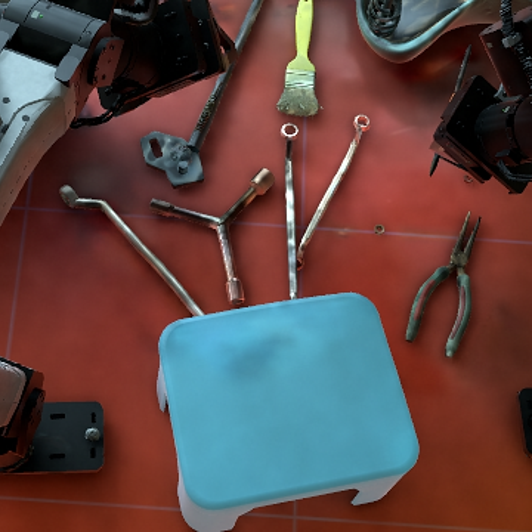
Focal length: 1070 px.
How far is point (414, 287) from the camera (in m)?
1.156
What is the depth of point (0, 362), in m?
0.898
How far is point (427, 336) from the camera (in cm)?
113.5
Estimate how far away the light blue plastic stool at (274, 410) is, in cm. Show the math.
Physical size ≈ 21.1 cm
Opposite edges: (172, 430), (401, 386)
Size in pixels = √((401 − 172)² + (430 − 386)²) = 233 px
Distance from the camera = focal length × physical size ÷ size in pixels = 1070 × 21.1 ÷ 233 = 96.9 cm
